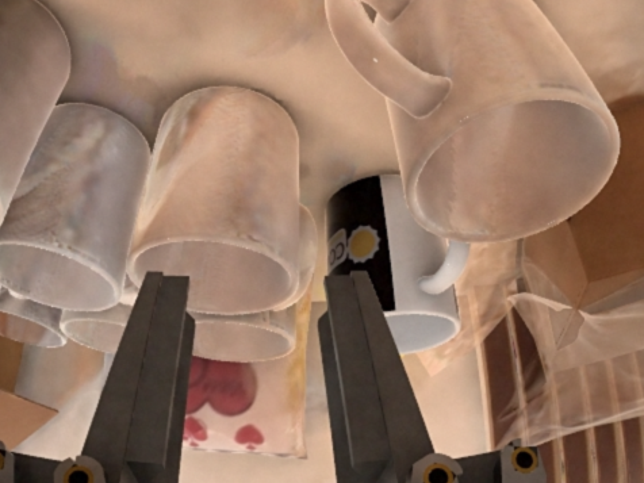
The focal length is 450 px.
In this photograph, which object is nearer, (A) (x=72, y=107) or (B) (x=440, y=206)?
(B) (x=440, y=206)

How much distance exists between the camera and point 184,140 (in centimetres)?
19.3

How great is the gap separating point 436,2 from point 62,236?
7.16 inches

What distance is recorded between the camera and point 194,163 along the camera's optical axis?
18.4 cm

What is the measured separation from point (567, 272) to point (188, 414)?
28.1 cm

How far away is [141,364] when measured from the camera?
9.2 cm

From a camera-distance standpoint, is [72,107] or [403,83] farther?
[72,107]

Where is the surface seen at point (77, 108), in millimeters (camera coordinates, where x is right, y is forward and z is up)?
(-131, 208, 72)

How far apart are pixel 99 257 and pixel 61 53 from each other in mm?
100

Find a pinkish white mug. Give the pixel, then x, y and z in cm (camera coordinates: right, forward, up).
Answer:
(238, 242), at (-3.2, 16.9, -0.1)

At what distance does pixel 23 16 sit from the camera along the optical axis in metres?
0.144

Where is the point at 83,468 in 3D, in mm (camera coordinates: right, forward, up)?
(-42, 66, -42)

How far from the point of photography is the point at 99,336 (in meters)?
0.306

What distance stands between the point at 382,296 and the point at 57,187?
6.84 inches

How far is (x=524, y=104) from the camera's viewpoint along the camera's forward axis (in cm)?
19.0

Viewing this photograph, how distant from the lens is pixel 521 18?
0.128 metres

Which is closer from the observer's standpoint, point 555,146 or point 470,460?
point 470,460

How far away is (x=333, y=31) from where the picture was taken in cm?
12.3
